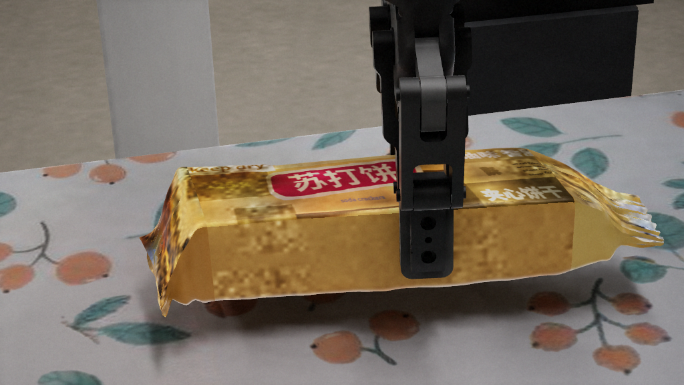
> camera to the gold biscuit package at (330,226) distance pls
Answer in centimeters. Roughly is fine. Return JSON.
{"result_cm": 56}
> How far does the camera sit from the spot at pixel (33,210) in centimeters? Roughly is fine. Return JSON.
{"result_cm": 70}
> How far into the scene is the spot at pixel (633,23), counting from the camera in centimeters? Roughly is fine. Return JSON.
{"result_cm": 93}
